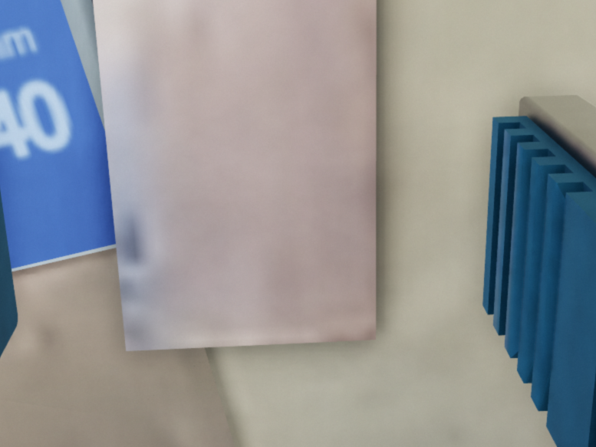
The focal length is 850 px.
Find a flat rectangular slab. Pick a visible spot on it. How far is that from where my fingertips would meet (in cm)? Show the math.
Where the fingertips would meet: pixel (248, 217), depth ≈ 8.4 cm
Flat rectangular slab: pixel (201, 213), depth ≈ 10.4 cm
Forward = object depth - fingertip depth = 10.4 - 8.4 = 2.0 cm
Right of the fingertips ≈ -0.7 cm
Down from the fingertips ≈ 0.1 cm
Distance = √(forward² + right² + down²) = √(2.0² + (-0.7)² + 0.1²) = 2.1 cm
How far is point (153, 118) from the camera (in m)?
0.10
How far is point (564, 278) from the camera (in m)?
0.06
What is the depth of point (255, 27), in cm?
9.7
